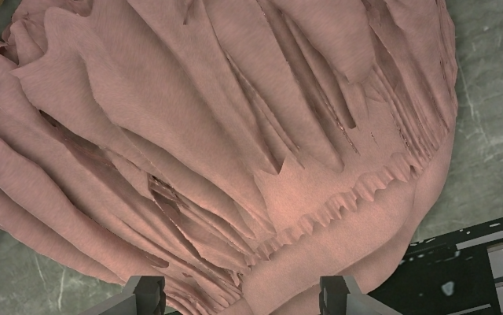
> alignment move for the spot at pixel <198, 214> in centimetres? No need to be exact. Write numbers in words.
Three centimetres left / one centimetre up.
> am i left of the spot at pixel <269, 19>
Yep.
> What's the distance from my viewpoint to the spot at pixel <198, 214> in centimetres? No need to be exact. Write numbers in words.
Twenty-five centimetres.
> hmm, the spot at pixel <416, 37>... left of my hand or right?
Right.
